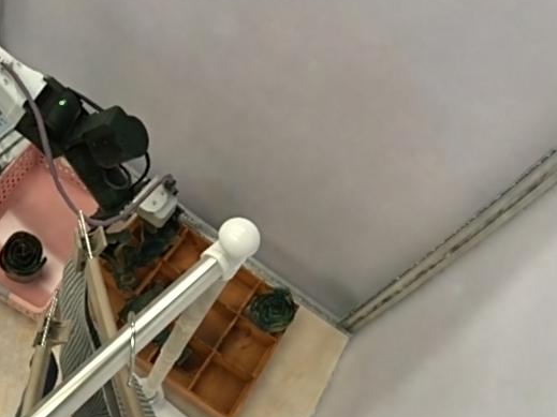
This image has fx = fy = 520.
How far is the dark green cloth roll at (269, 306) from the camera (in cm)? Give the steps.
True size: about 7.7 cm
Opposite edges: (257, 296), (289, 324)
Size in the image = sqrt((289 - 257)^2 + (324 - 296)^2) = 43 px
Distance from the camera = focal length * true size / size in the image = 520 * 7.7 / 43 = 93.1 cm
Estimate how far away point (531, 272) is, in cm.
55.1
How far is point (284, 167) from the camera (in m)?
0.874
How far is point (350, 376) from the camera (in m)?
0.883
